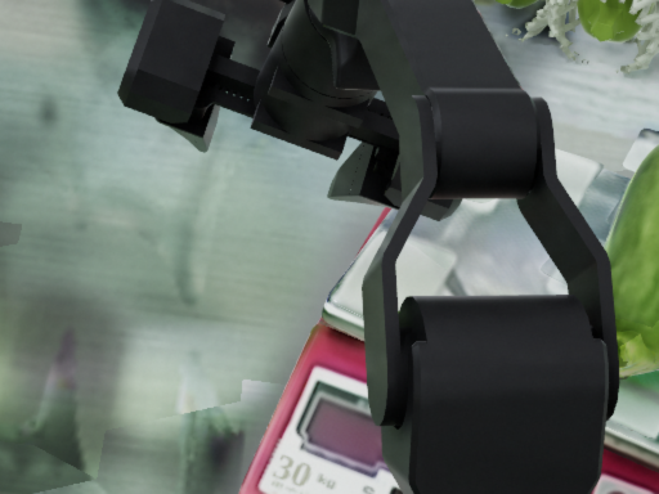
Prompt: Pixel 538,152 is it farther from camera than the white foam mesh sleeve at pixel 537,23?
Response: no

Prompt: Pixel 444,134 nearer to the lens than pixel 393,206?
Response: yes

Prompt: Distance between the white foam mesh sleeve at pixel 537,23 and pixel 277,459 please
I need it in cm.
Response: approx. 54.5 centimeters

